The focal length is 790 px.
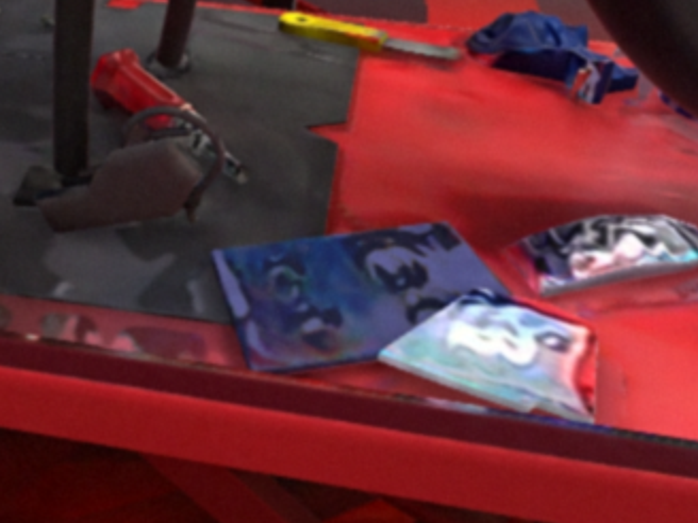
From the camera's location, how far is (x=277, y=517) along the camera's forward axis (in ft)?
1.762

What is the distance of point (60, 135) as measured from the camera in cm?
50.4

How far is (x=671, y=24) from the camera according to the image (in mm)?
516

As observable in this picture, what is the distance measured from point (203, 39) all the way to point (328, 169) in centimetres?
27.1

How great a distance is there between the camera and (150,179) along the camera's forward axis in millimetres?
460

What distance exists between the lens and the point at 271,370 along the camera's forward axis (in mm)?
406

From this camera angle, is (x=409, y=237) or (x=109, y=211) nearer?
(x=109, y=211)

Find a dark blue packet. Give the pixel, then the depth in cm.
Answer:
(324, 309), 45.2 cm

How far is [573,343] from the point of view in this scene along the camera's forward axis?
45.6cm

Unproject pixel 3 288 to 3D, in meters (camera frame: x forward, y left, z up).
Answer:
(0.438, 0.202, -0.015)

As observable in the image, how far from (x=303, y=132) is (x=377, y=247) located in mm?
168

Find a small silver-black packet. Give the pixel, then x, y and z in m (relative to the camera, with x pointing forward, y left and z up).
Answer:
[662,239], at (0.549, -0.200, 0.014)

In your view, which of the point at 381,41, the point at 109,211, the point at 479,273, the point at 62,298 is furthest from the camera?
the point at 381,41

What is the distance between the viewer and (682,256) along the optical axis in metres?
0.543

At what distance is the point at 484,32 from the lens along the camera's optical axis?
83.3 cm

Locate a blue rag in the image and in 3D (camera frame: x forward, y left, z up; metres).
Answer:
(513,47), at (0.786, -0.152, 0.201)

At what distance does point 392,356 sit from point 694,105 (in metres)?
0.295

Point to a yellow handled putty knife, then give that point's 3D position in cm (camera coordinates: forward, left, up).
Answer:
(360, 35), at (79.5, -0.9, 22.2)

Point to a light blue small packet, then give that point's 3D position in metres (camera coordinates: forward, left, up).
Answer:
(560, 356), at (0.441, -0.111, -0.051)

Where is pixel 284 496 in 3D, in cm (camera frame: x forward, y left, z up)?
(55.1, 4.6, -16.7)

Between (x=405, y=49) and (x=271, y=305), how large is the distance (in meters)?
0.421

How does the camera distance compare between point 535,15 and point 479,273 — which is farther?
point 535,15
